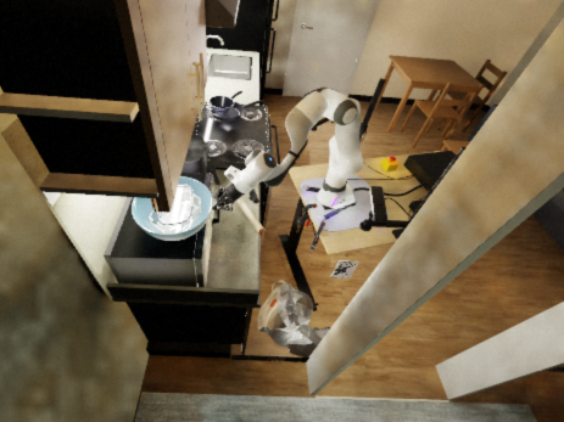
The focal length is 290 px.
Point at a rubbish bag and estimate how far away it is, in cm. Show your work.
Location: (285, 309)
Edge pixels: (272, 339), (298, 290)
Span in pixels = √((298 - 272)² + (339 - 290)²) = 55 px
Actual span ≈ 33.6 cm
Distance = focal length × actual span / span in pixels = 290 × 33.6 / 55 = 177.2 cm
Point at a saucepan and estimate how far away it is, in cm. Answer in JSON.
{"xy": [217, 105], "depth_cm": 219.8}
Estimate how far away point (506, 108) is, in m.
0.550
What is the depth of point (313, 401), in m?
1.727
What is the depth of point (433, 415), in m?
1.724
